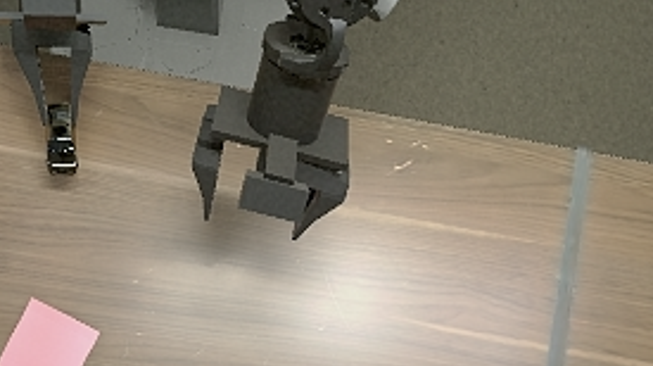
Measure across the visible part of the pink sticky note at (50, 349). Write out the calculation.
Physical size ~ 7.5 cm
Opposite edges: (14, 332), (81, 365)
Size in the image = sqrt((81 - 14)**2 + (365 - 332)**2) = 75 px
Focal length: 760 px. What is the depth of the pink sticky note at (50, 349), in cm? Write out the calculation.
Distance from the camera = focal length * physical size / size in the image = 760 * 7.5 / 75 = 76.0 cm
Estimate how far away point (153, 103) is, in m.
0.798
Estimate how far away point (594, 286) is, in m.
0.798
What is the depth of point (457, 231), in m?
0.797
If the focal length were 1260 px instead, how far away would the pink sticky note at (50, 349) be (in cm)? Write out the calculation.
Distance from the camera = focal length * physical size / size in the image = 1260 * 7.5 / 75 = 126.0 cm
